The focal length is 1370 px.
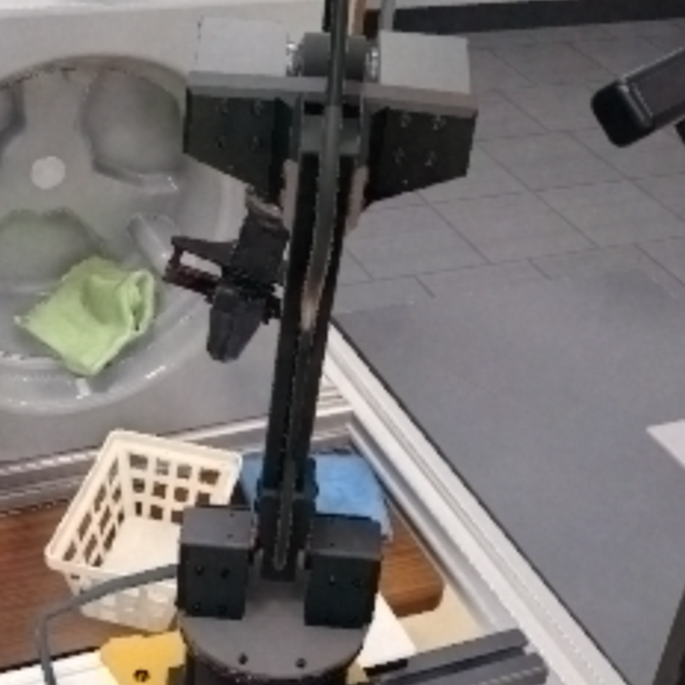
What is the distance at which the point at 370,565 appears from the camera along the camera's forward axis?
65.9cm

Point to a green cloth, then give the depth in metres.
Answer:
(63,326), 1.005 metres

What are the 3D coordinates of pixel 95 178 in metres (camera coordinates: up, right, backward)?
(0.122, -0.184, -1.013)

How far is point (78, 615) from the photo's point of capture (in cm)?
92.5

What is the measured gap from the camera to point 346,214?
0.498m

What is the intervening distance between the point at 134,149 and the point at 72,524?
0.294m

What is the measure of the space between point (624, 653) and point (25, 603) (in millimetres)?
504

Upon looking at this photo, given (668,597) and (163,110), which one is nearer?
(163,110)

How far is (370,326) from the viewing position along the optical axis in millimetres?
1523

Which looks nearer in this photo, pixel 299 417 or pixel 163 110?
pixel 299 417

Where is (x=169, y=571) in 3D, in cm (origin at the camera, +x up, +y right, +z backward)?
(-12.5, -9.4, -74.9)

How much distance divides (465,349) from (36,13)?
78.8 centimetres

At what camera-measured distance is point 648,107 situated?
591 millimetres

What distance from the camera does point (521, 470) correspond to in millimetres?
1337

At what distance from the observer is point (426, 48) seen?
1.692 feet

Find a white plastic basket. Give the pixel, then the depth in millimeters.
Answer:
[152,550], 985 millimeters

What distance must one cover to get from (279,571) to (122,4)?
1.237 ft

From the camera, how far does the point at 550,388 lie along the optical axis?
1463 mm

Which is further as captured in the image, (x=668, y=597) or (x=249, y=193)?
(x=668, y=597)
